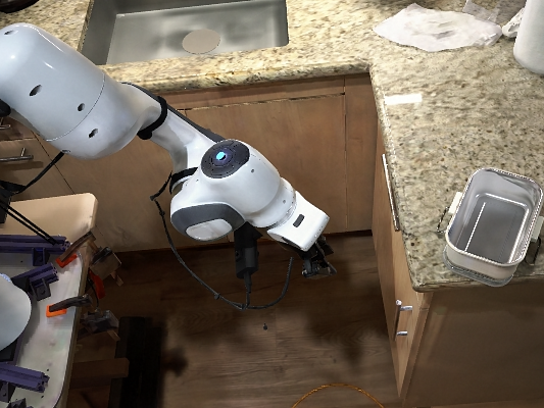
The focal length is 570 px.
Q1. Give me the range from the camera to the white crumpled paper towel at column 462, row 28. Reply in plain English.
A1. Somewhere near 134 centimeters.

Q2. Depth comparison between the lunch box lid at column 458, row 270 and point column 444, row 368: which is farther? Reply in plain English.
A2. Point column 444, row 368 is the more distant one.

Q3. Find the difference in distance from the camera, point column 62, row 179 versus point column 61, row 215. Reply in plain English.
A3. The gap is 34 centimeters.

